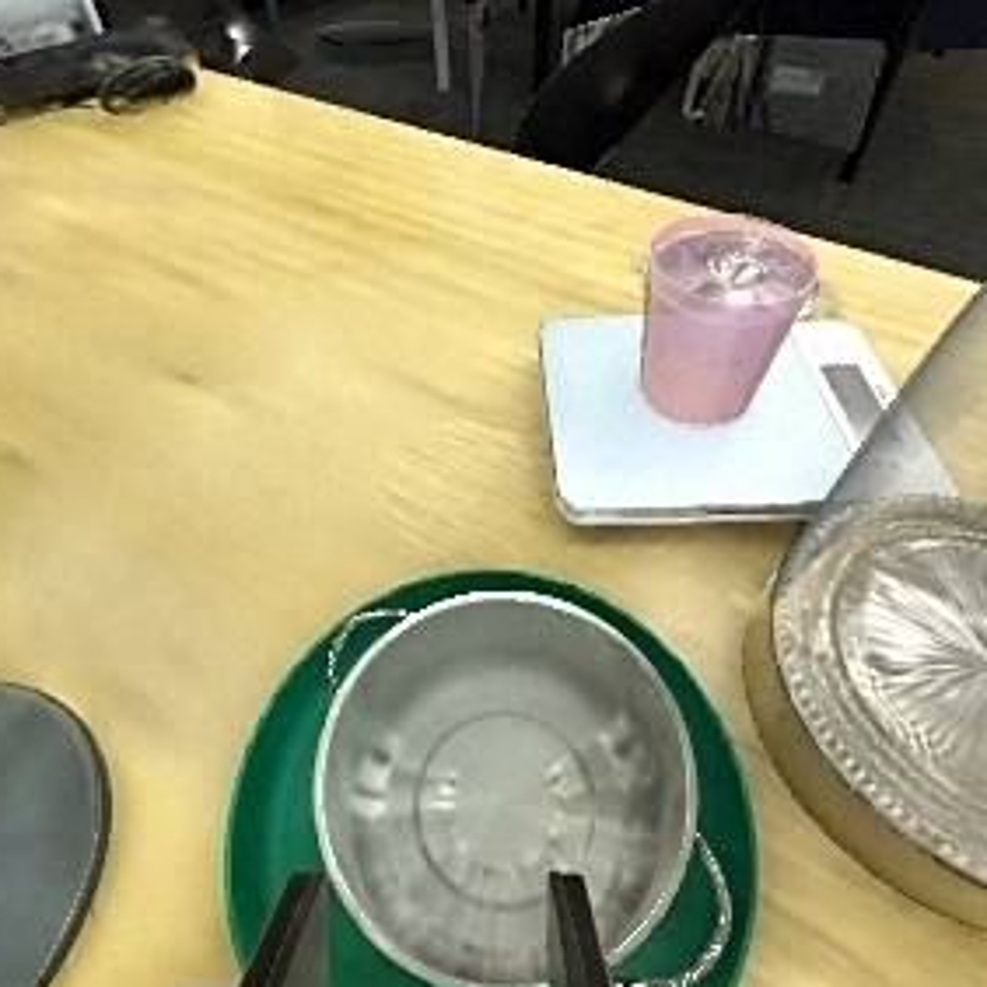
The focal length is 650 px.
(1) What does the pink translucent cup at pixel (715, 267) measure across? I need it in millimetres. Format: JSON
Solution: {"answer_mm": 63}
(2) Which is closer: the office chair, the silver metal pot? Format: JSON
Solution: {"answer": "silver metal pot"}
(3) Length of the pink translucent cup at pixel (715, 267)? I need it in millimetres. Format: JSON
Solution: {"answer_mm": 104}
